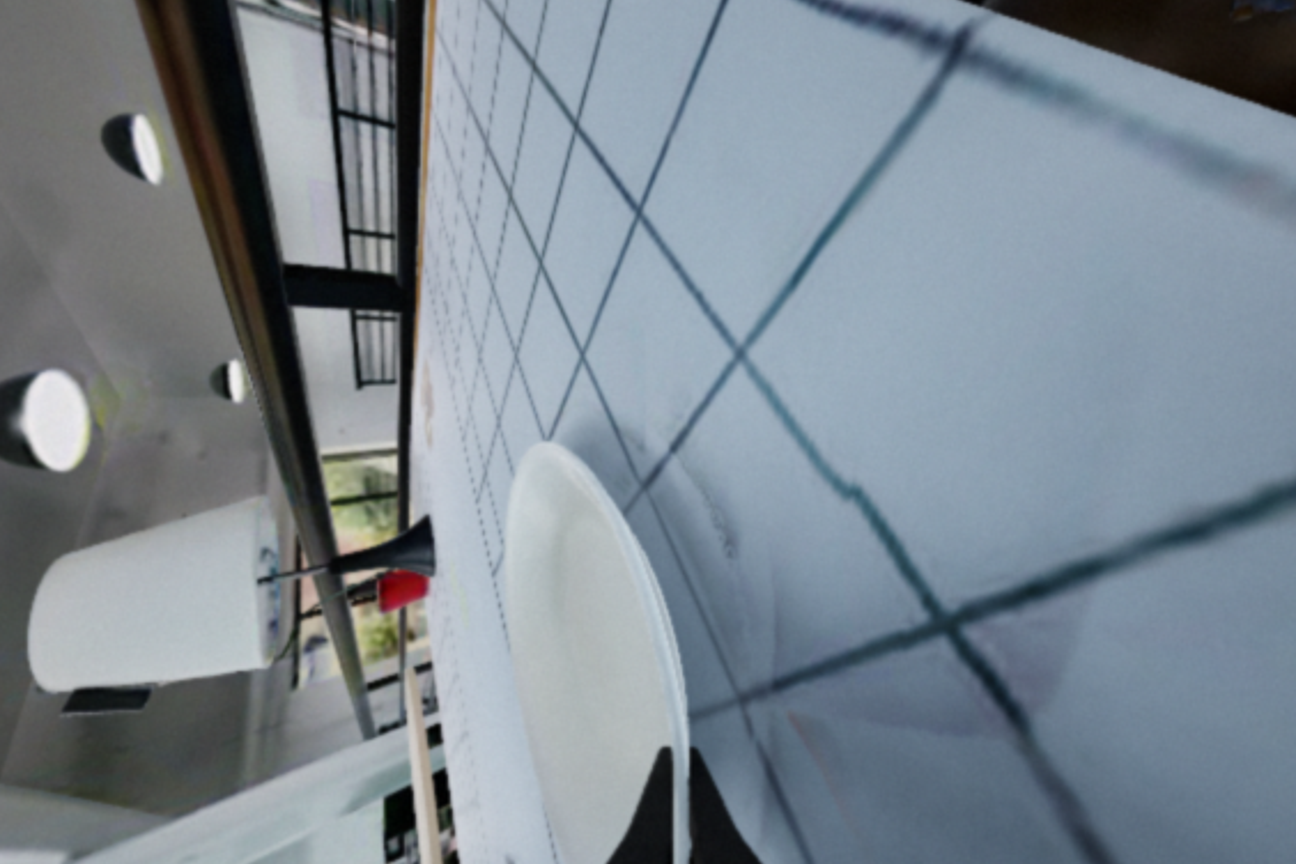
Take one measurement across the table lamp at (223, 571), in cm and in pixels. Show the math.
Actual size ~ 19.9 cm
Edge pixels: (205, 512), (253, 668)
Size in the image = sqrt((253 - 205)**2 + (668 - 512)**2) = 163 px
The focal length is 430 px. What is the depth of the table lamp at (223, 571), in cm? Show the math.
Distance from the camera = focal length * actual size / size in the image = 430 * 19.9 / 163 = 52.5 cm
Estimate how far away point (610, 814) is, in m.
0.16
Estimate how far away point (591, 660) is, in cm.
17.9
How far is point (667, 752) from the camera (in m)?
0.11
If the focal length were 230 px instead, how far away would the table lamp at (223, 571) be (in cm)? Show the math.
Distance from the camera = focal length * actual size / size in the image = 230 * 19.9 / 163 = 28.1 cm
